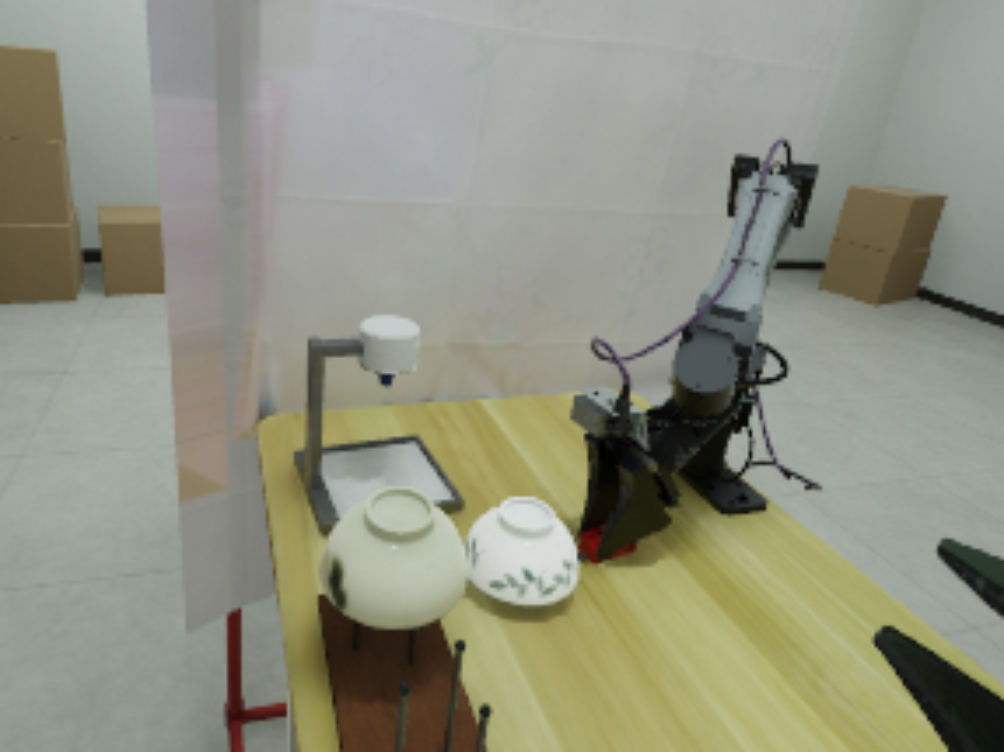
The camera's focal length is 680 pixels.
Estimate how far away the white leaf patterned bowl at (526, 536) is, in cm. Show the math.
Actual size ~ 10.3 cm
Opposite edges: (483, 516), (564, 597)
Size in the image = sqrt((564 - 483)**2 + (597 - 516)**2) = 115 px
Depth = focal length * actual size / size in the image = 680 * 10.3 / 115 = 60.9 cm
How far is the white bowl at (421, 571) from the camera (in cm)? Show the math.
Actual size ~ 10.1 cm
Opposite edges: (344, 615), (445, 514)
Size in the image = sqrt((445 - 344)**2 + (615 - 514)**2) = 143 px
Depth = focal length * actual size / size in the image = 680 * 10.1 / 143 = 48.0 cm
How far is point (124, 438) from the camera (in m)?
2.178
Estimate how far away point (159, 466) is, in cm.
205.2
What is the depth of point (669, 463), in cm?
66.9
